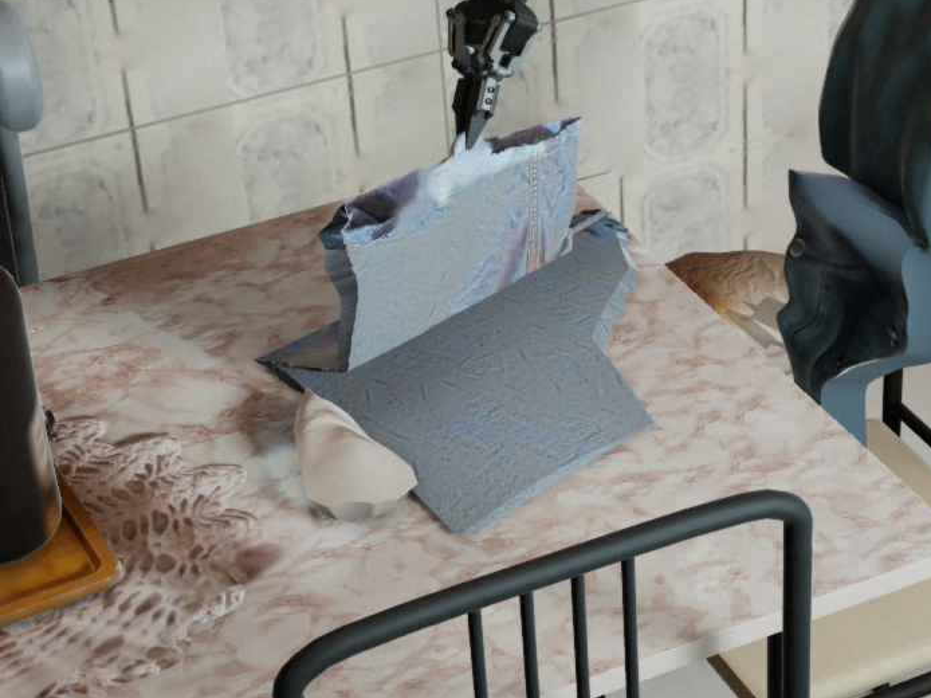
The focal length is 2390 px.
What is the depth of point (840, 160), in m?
2.531
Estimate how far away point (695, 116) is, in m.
3.482
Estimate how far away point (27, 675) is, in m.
1.887
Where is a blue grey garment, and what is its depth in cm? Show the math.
Position in the image: (491, 316)
Endpoints: (384, 182), (564, 476)
Size in the image = sqrt((564 - 384)^2 + (476 - 182)^2) = 345 px
Actual size: about 29.8 cm
Distance from the camera = focal length * actual size / size in the image = 2390 * 29.8 / 345 = 206.4 cm
